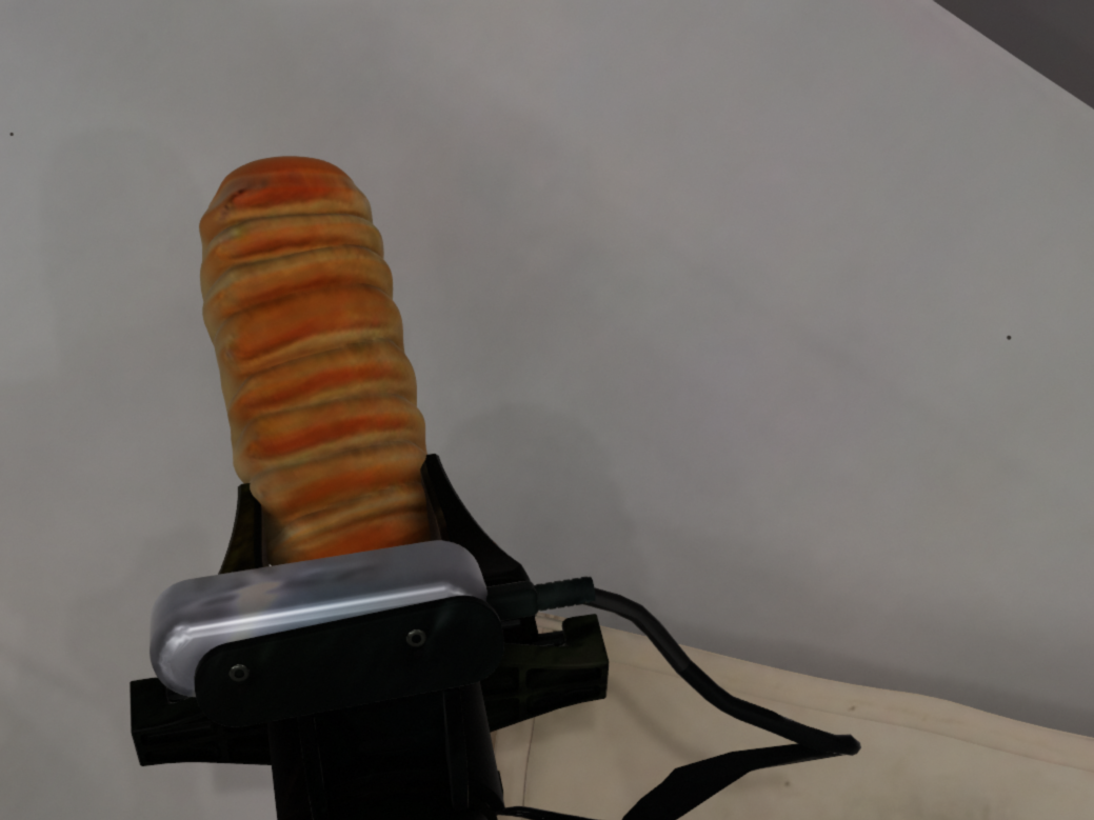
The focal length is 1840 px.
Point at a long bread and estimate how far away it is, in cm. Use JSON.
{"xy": [344, 417], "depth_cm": 59.4}
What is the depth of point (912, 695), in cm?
69.9
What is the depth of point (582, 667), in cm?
55.2
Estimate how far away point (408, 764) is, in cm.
50.4
